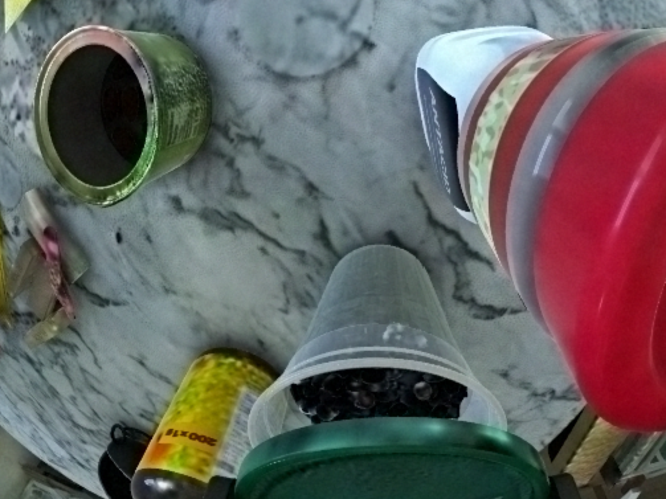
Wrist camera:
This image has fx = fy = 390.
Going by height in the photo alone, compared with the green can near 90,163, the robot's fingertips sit lower.
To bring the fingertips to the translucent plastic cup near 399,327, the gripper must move 0.3 cm to the right, 1.4 cm up and 5.3 cm forward.
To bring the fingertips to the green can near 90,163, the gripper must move 17.2 cm to the left, 6.5 cm up and 11.5 cm forward.
